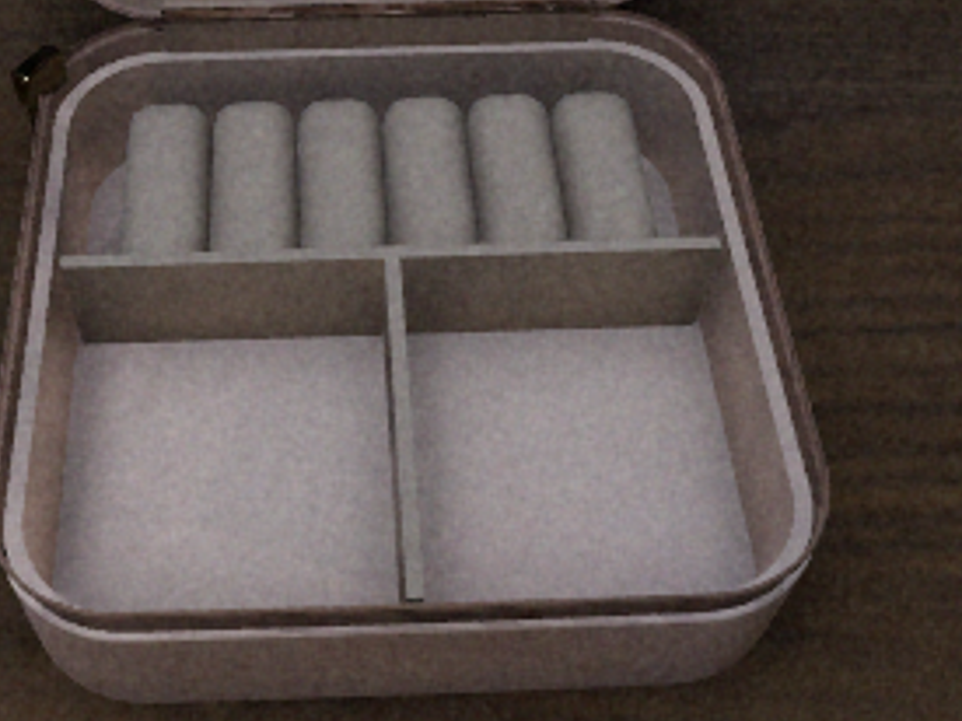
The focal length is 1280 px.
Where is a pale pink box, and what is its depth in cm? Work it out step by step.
Pixel: (250, 309)
Opposite edges: (34, 141), (738, 141)
Size in the image = 738 − 34 = 704 px
Actual size ≈ 10.1 cm
Distance from the camera = focal length × actual size ÷ size in the image = 1280 × 10.1 ÷ 704 = 18.4 cm
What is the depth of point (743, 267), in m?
0.171
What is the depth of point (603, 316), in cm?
18.6
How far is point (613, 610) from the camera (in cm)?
14.3
